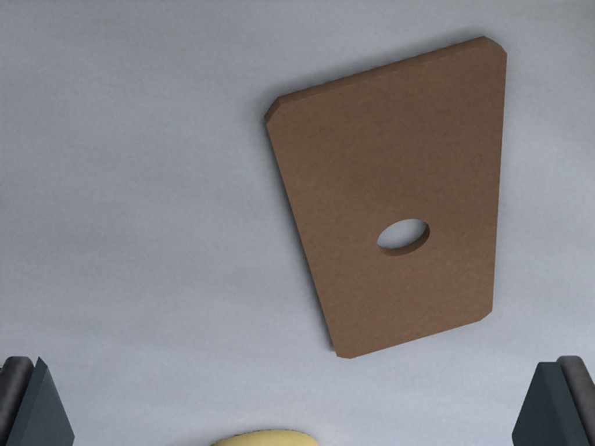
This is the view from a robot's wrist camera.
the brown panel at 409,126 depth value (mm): 261
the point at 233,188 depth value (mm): 274
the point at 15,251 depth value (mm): 274
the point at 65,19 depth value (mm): 205
